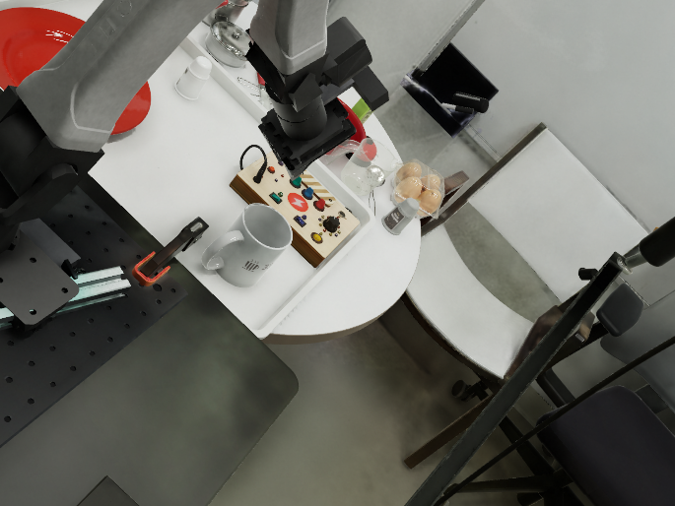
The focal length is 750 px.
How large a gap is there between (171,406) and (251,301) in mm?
366

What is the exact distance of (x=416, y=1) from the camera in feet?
7.272

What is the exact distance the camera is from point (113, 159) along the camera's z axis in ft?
3.558

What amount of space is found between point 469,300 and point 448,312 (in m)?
0.161

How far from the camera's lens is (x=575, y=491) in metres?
2.499

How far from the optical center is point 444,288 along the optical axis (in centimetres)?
205.8

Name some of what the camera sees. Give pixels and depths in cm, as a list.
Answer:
- mug (255, 243): 101.1 cm
- white shaker (200, 74): 124.3 cm
- grey shaker (410, 205): 136.7 cm
- clear measuring cup (361, 182): 137.8 cm

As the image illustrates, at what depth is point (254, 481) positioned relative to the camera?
5.866 feet

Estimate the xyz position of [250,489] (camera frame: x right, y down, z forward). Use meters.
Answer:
(-0.205, 0.561, 1.768)

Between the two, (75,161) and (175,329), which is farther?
(175,329)

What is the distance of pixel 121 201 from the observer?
3.429 feet

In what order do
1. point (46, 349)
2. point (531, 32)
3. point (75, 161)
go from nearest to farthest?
1. point (75, 161)
2. point (46, 349)
3. point (531, 32)

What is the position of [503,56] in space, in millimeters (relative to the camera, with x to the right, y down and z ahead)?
(473, -561, 2153)

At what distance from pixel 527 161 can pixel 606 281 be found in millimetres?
1595

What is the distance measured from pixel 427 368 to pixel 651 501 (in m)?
0.785

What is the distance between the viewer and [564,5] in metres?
2.030

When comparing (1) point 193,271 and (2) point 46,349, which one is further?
(1) point 193,271

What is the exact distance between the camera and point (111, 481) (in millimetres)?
628
